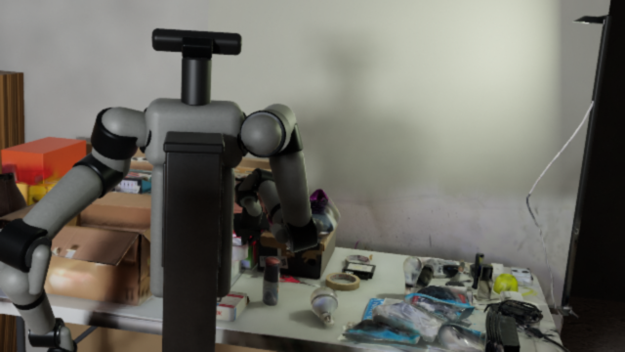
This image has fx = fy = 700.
- distance from the spot at column 145, row 69 to the black power strip located at column 500, row 341 (m): 1.6
- range the spot at column 73, row 119 to the spot at column 329, row 254 (m): 1.2
- further back: the black power strip located at column 500, row 341 or the spot at column 129, row 9: spot at column 129, row 9
